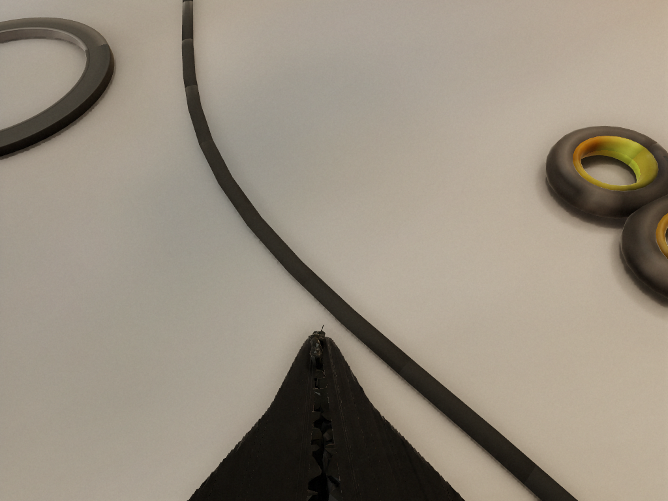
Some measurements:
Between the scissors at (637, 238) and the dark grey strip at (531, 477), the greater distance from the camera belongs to the scissors.
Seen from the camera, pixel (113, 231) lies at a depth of 5.2 in.
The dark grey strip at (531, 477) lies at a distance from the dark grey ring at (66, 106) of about 7.9 in.
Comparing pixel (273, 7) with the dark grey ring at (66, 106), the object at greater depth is pixel (273, 7).
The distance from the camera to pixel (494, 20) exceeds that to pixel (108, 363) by 3.3 in.
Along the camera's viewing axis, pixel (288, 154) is 5.8 in out.
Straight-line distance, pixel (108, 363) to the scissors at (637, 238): 6.0 in.
